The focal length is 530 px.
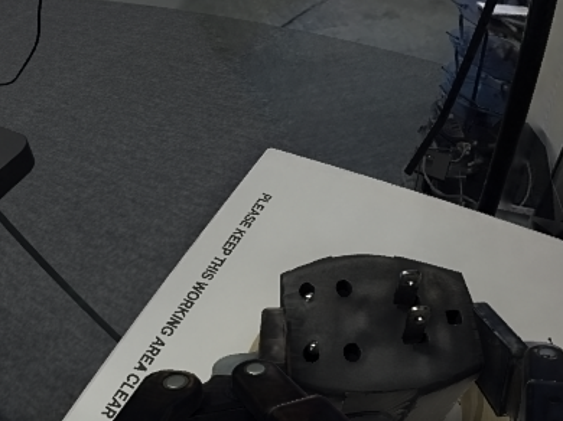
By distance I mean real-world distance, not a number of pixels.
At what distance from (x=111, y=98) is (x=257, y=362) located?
175.8 centimetres

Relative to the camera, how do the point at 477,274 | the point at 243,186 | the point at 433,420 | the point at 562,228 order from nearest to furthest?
the point at 433,420, the point at 477,274, the point at 243,186, the point at 562,228

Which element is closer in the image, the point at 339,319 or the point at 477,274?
the point at 339,319

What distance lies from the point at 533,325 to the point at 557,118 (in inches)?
27.90

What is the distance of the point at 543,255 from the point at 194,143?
1.341m

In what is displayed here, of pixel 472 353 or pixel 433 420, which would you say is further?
pixel 433 420

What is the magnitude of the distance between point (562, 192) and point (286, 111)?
0.920 m

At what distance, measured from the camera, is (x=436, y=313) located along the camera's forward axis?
0.510ft

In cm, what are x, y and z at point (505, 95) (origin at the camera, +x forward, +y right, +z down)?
(149.6, 68.8, -35.7)

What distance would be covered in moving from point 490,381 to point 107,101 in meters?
1.759

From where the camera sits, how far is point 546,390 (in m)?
0.095

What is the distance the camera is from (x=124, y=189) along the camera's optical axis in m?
1.400

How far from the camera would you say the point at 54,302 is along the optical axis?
1.141 m

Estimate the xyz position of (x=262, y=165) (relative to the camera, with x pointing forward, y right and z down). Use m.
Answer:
(0.330, -0.012, -0.029)

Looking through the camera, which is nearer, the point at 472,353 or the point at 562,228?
the point at 472,353

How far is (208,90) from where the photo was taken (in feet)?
5.687

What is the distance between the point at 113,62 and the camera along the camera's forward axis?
1.908m

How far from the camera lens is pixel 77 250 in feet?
4.104

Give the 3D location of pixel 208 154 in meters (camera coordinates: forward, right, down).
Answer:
(1.491, -0.208, -0.159)

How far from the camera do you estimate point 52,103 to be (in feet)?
5.685

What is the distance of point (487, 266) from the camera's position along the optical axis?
0.269 metres

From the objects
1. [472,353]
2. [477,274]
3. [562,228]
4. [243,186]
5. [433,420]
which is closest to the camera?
[472,353]

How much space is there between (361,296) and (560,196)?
944 millimetres
